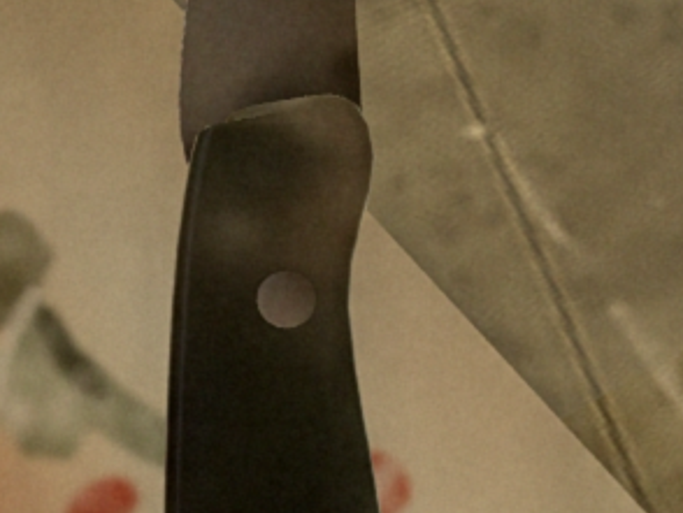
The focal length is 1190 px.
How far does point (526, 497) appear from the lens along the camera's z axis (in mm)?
208

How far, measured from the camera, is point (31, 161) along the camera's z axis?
203 mm

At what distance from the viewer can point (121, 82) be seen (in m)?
0.215

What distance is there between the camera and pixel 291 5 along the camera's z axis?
0.128 m

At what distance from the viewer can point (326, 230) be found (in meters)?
0.112

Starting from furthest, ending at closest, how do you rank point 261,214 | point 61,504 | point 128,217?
point 128,217
point 61,504
point 261,214

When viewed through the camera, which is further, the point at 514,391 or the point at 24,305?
the point at 514,391

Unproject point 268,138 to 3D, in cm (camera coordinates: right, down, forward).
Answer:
(-0.7, -1.1, 11.4)

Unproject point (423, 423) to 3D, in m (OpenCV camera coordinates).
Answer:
(0.014, 0.029, 0.207)

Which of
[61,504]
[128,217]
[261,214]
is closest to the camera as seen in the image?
[261,214]

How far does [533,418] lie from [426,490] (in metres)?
0.026

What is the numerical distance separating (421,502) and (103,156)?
81 millimetres

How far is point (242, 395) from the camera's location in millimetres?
106

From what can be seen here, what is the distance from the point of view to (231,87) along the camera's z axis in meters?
0.124

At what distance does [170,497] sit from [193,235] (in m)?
0.024

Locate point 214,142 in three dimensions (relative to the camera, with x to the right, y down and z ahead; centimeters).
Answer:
(-1.2, -1.1, 11.4)

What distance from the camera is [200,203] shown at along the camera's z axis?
0.112 m

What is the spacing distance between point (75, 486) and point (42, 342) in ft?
0.079

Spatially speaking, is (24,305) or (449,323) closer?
(24,305)

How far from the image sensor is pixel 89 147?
0.207 metres

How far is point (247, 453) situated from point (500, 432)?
113mm
